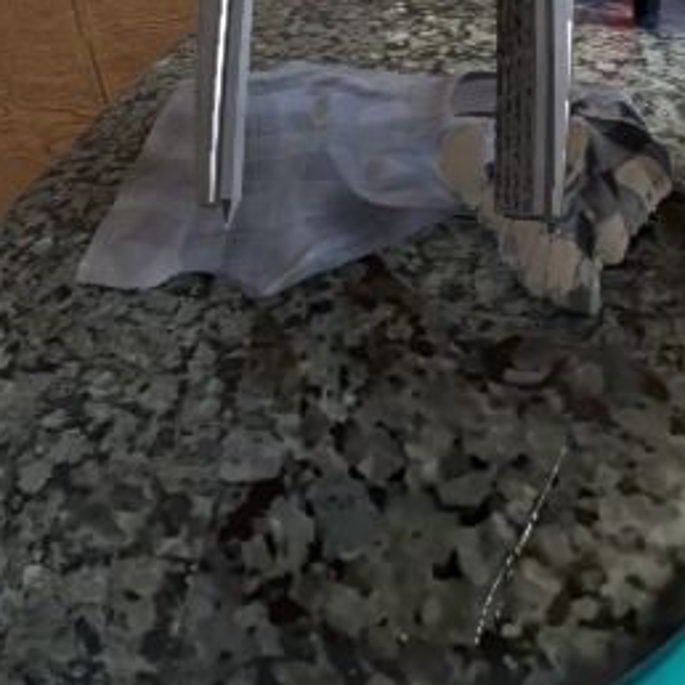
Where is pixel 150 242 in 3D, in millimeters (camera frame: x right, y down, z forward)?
(-68, -33, 227)

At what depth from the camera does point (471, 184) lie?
21.9 cm

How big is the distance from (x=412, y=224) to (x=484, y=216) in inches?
0.93

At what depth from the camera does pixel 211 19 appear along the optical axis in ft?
0.342

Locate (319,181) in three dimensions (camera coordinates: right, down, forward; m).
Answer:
(-0.008, -0.058, 0.238)

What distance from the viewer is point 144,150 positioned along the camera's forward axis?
0.278 meters

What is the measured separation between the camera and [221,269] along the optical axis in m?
0.212

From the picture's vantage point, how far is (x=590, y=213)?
0.192 m

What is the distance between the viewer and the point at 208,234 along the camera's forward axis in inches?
8.85

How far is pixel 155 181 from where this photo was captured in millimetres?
255

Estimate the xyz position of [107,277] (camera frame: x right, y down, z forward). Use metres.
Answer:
(-0.079, -0.019, 0.217)

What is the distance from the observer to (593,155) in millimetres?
206

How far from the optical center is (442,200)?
21.8cm
